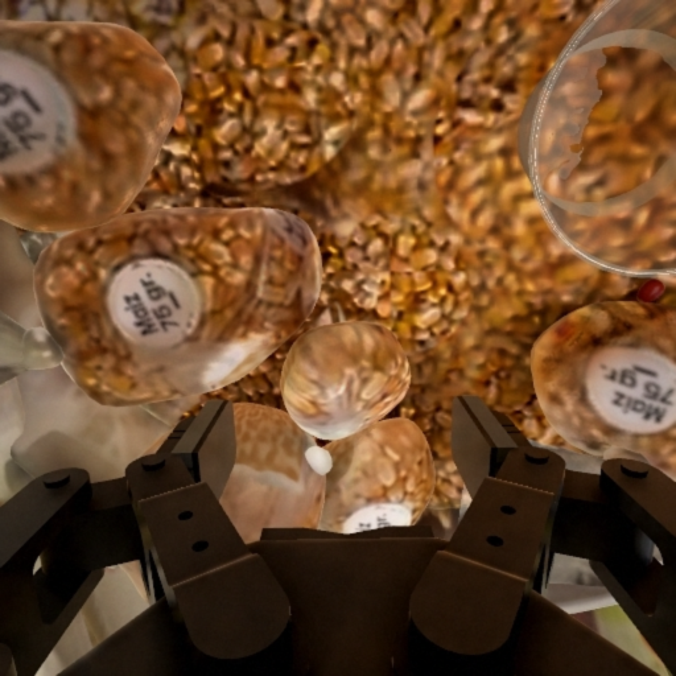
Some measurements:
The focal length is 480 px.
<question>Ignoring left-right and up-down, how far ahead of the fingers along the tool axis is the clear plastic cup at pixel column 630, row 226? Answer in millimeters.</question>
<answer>26mm or so.</answer>
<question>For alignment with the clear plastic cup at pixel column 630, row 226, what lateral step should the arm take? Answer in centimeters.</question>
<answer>Looks like 9.8cm right.</answer>
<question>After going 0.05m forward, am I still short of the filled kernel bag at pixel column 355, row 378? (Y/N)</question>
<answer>N</answer>
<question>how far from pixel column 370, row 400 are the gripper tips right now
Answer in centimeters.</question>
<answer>The fingertips are 4.2cm from pixel column 370, row 400.</answer>
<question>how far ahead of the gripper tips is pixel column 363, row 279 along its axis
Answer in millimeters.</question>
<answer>Around 77mm forward.</answer>
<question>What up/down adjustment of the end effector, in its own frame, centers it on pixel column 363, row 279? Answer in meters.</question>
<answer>Go 0.036m up.</answer>
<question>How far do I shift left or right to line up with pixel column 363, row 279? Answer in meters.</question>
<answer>0.010m right or so.</answer>
